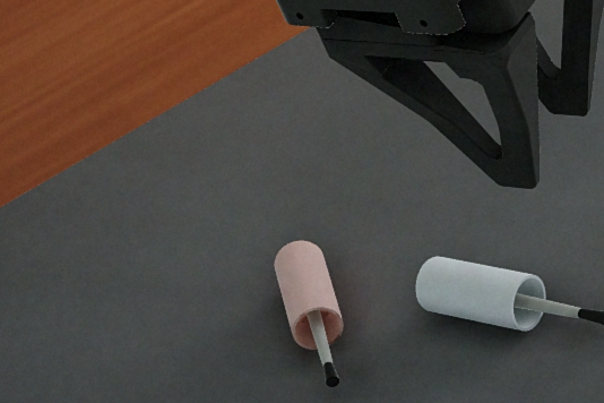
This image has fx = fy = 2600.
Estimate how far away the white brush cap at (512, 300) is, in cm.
83.6
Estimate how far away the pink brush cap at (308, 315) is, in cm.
85.0
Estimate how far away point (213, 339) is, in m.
0.910
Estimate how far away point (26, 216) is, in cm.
101.4
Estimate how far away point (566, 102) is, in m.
0.829
